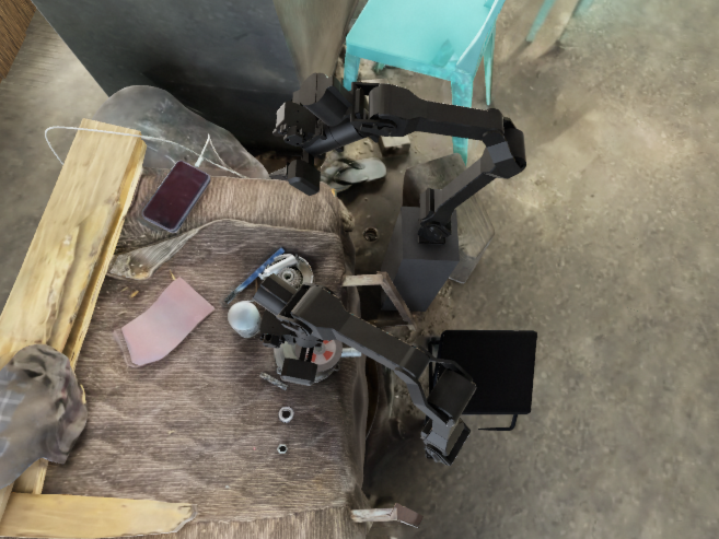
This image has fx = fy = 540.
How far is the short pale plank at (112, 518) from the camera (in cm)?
90.6
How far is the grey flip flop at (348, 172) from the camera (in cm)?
176.7
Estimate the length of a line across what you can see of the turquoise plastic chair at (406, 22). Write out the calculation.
Physical span ≈ 41.4 cm
Endpoints: (359, 15), (495, 35)
Span in the image = √((495 - 359)² + (35 - 15)²) = 137 px
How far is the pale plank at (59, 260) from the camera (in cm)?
100.7
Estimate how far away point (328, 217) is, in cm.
125.5
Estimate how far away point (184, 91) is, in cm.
161.3
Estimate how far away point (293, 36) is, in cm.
139.6
